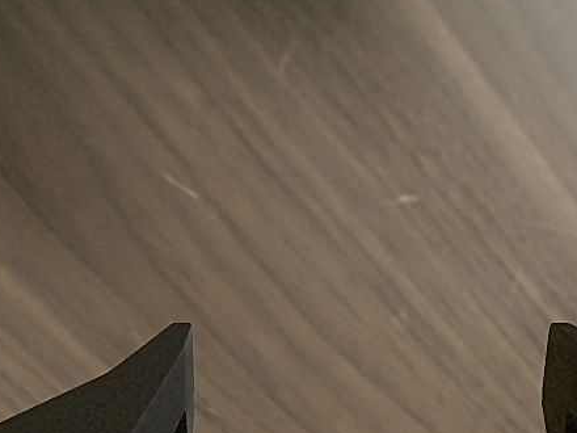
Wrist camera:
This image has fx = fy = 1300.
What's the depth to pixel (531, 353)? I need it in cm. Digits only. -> 29.0
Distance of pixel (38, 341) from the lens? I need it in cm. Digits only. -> 28.8
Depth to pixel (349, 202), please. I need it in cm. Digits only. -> 26.9
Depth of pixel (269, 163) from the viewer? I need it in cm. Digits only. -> 26.4
